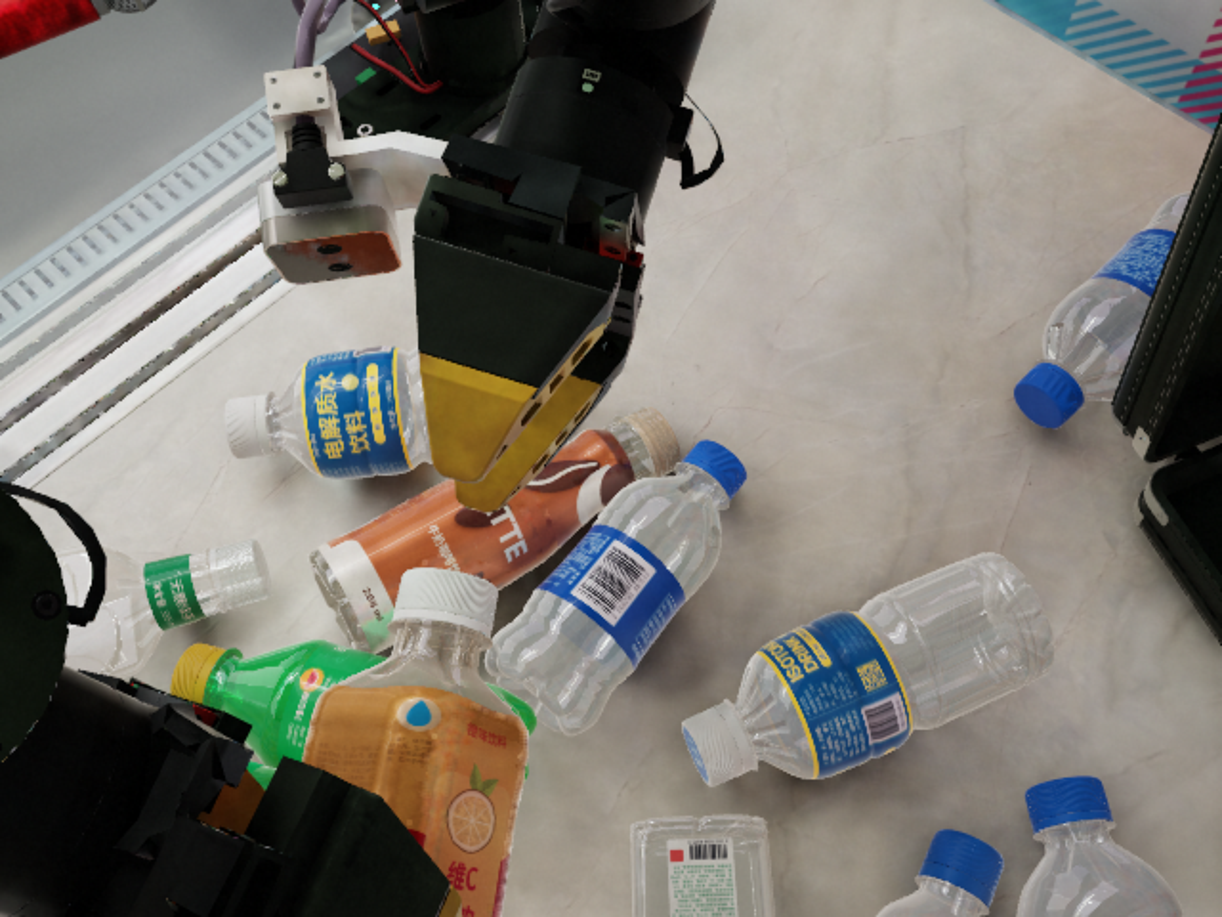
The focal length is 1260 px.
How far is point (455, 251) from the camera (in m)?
0.365
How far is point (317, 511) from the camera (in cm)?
64.8
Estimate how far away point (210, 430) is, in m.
0.674
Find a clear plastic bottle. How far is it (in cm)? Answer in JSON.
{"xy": [539, 660], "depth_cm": 54.3}
